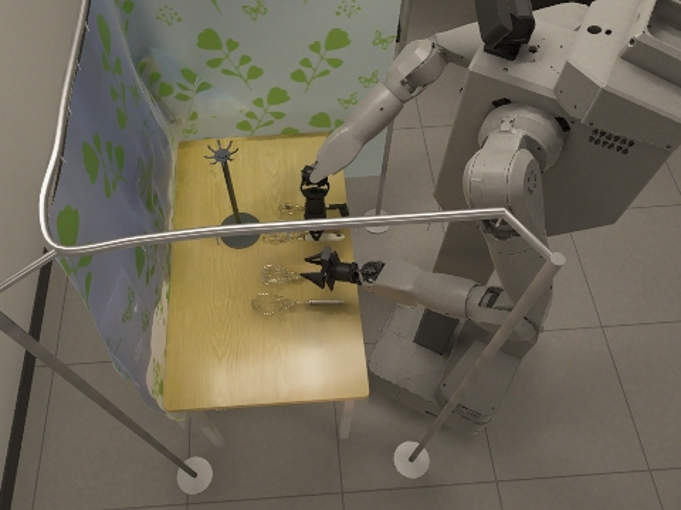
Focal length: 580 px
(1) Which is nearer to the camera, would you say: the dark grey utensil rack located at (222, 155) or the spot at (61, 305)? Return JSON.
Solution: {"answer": "dark grey utensil rack located at (222, 155)"}
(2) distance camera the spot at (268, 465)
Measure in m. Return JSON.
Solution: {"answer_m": 2.30}
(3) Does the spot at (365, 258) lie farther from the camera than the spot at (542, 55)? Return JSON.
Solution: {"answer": true}
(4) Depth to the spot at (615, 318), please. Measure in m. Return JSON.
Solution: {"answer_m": 2.65}
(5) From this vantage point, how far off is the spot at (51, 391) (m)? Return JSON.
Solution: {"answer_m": 2.41}
